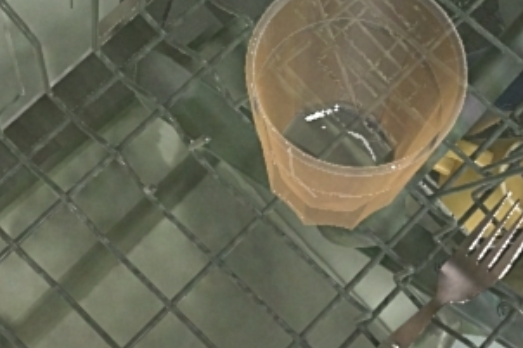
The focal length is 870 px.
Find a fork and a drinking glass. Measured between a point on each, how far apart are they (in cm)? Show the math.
Fork: at (468, 274), depth ≈ 47.7 cm
Drinking glass: at (361, 99), depth ≈ 44.0 cm
Offset across the image ≈ 11.2 cm
Depth offset = 47.7 − 44.0 = 3.7 cm
Distance = √(offset across the image² + depth offset²) = √(11.2² + 3.7²) = 11.8 cm
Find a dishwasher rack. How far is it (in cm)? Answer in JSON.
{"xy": [187, 109], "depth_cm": 48.1}
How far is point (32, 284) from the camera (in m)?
0.63
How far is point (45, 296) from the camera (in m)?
0.63
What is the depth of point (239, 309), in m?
0.74
